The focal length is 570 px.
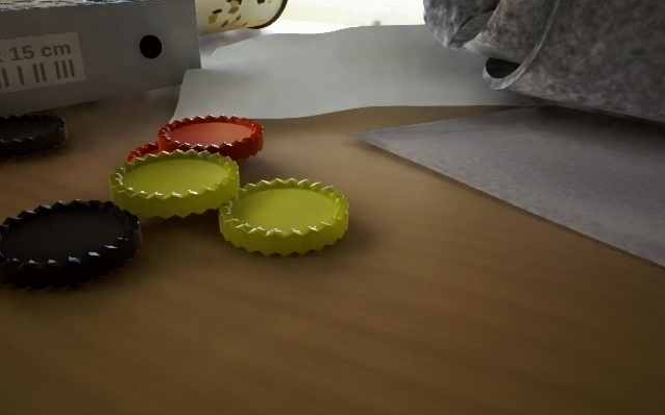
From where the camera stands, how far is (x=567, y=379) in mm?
96

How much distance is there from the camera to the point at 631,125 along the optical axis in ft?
0.700

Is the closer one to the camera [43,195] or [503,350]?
[503,350]

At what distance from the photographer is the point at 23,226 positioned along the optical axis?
13.3 centimetres

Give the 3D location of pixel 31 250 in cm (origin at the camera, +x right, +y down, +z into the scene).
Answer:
(-6.5, 0.9, 12.3)

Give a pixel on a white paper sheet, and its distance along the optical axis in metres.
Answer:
[564,186], 0.165 metres

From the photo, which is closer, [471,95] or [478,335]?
[478,335]

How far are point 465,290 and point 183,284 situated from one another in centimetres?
5.9

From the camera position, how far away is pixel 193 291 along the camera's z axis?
118 mm

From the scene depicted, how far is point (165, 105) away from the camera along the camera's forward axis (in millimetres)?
244

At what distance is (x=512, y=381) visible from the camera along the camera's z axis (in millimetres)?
96

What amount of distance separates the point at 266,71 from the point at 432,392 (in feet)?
0.658

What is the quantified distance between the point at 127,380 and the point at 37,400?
0.045 ft

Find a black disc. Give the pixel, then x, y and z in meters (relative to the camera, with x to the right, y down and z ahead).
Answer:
(105, 244), at (-0.050, 0.008, 0.126)

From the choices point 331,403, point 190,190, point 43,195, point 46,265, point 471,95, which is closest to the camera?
point 331,403

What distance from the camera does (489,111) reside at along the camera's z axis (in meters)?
0.244

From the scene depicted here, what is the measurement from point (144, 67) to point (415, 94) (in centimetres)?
11.9

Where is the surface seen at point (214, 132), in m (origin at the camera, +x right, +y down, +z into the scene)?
(-0.037, -0.024, 0.180)

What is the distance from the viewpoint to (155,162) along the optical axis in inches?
6.16

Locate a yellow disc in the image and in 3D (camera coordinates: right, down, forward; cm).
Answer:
(260, 222), at (-1.7, 0.4, 13.6)
